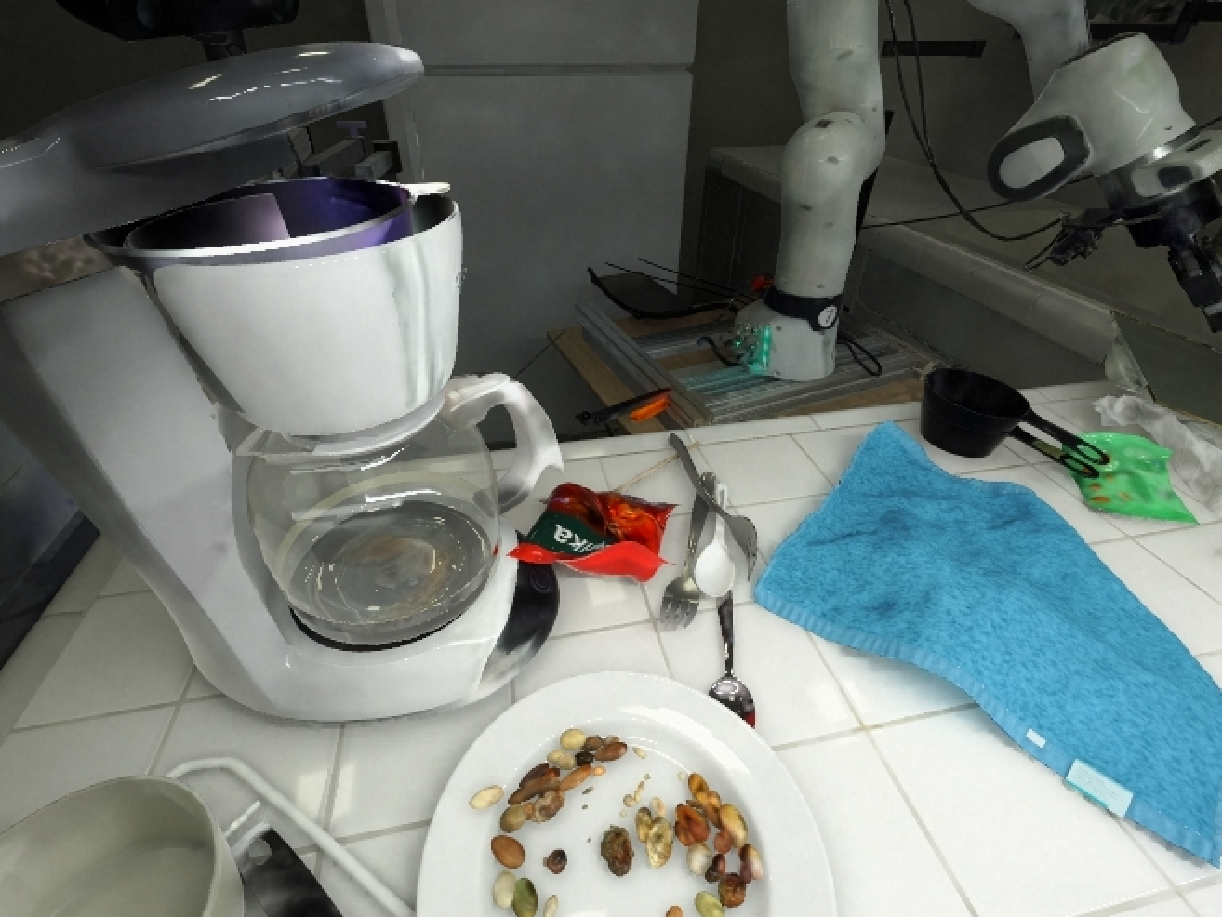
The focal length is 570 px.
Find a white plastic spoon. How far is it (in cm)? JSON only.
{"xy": [713, 558], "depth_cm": 49.1}
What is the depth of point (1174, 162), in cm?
59.4
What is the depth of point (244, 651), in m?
0.327
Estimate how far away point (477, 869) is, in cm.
29.2
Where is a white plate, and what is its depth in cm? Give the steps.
Location: (744, 765)
Endpoints: (429, 824), (816, 824)
Apparent size = 816 - 429 = 387 px
True size ≈ 20.5 cm
Depth = focal length × true size / apparent size = 570 × 20.5 / 387 = 30.2 cm
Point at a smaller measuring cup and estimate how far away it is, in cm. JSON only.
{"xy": [973, 439], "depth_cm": 59.2}
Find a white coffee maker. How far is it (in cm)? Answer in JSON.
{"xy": [25, 354], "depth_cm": 19.3}
